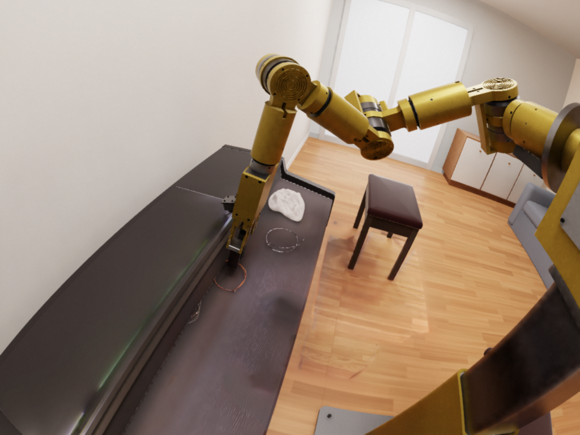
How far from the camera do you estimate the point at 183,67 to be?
657mm

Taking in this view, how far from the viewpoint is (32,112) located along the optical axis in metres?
0.281

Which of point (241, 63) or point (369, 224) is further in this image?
point (369, 224)

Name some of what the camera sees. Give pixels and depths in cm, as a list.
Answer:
- white cloth (286, 204): 82.8 cm
- bench (387, 213): 147.5 cm

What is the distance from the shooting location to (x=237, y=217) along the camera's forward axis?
0.481 metres

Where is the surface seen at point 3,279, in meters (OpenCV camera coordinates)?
(-0.472, 0.102, 0.279)

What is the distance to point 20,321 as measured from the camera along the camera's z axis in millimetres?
314

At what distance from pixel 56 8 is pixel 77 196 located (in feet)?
1.158

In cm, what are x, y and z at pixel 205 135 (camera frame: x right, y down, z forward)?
(-29.7, -28.9, 92.8)

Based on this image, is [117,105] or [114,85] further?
[117,105]

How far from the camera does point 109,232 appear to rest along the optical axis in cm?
56.1

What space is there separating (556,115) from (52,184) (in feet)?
2.996

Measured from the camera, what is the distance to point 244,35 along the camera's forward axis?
0.939m

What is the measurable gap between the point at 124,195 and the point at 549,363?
2.857 feet

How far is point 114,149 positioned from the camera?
0.512m

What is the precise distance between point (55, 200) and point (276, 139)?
0.415 meters

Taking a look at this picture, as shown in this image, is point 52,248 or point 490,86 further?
point 490,86

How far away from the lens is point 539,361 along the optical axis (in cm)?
24.6
